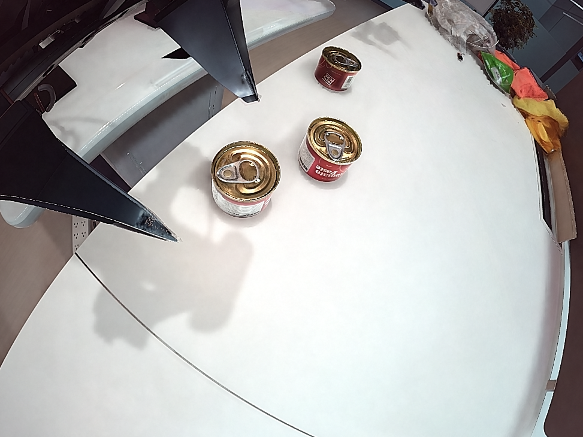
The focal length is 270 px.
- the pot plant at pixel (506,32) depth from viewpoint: 562 millimeters
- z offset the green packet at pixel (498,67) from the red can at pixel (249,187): 331 millimeters
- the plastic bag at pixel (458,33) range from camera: 548 millimeters
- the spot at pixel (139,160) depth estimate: 521 millimeters
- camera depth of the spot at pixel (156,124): 493 millimeters
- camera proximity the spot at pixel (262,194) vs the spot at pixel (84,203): the spot at pixel (84,203)
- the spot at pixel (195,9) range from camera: 98 millimeters
